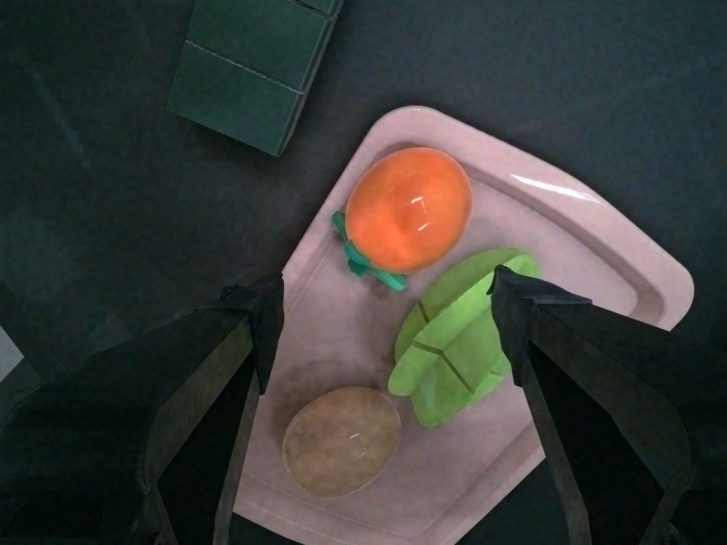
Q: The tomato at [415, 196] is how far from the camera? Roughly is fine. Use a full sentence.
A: From the viewpoint of this photo, the tomato at [415, 196] is 18 centimetres away.
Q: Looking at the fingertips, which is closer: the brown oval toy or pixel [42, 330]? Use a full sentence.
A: Comparing the brown oval toy with pixel [42, 330], the fingertips are nearer to the brown oval toy.
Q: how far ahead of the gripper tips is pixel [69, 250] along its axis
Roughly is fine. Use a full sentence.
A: Looking down the gripper's axis, the fingertips are behind pixel [69, 250] by 8 centimetres.
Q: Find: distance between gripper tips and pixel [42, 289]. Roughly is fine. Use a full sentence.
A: The gap between the jaw tips and pixel [42, 289] is about 17 centimetres.
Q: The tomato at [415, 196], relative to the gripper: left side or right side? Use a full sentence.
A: Aligning the TCP with the tomato at [415, 196] requires a shift to the right.
